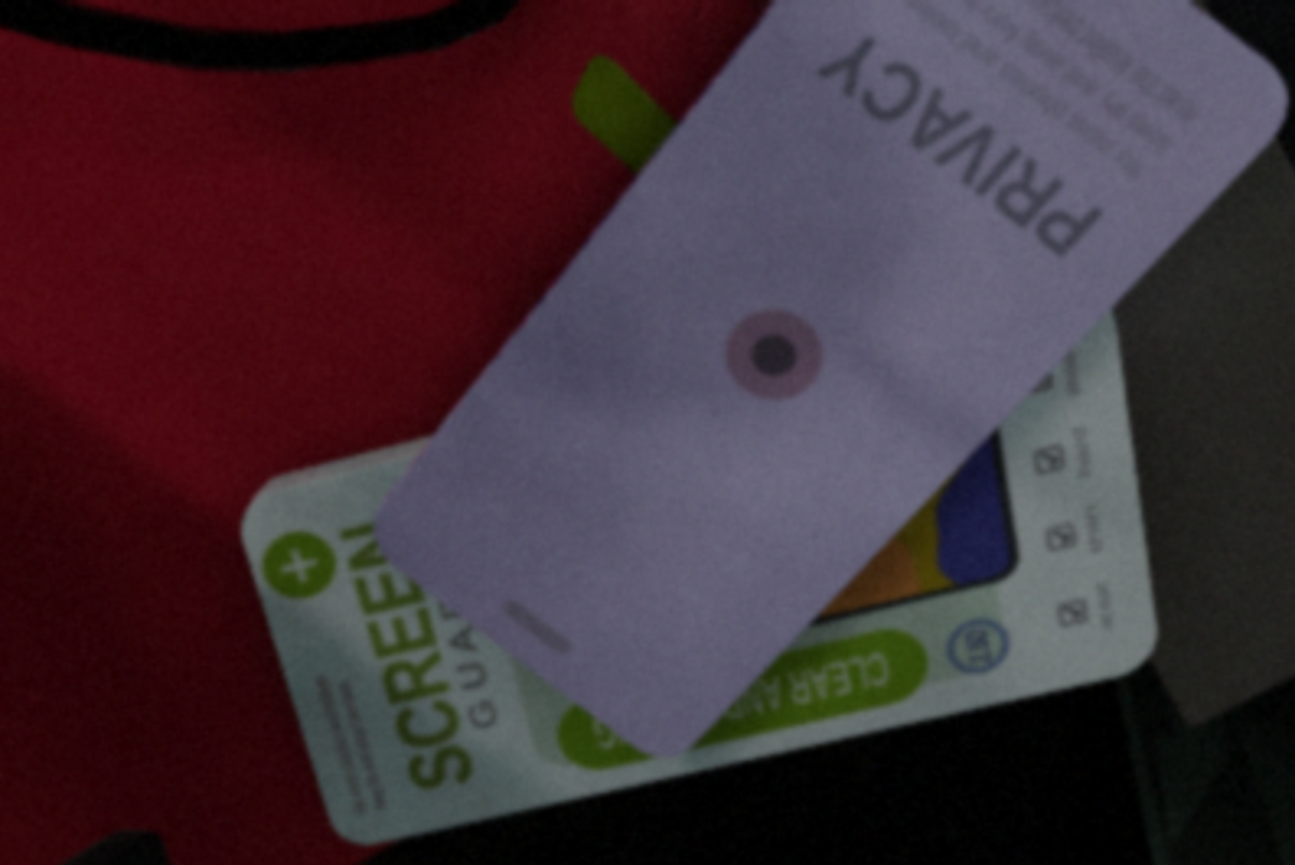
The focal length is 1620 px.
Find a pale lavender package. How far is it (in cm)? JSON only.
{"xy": [732, 363], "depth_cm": 24.2}
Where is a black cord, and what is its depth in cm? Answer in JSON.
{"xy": [295, 57], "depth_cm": 17.5}
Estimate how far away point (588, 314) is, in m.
0.238
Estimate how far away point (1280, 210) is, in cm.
26.2
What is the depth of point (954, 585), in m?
0.266
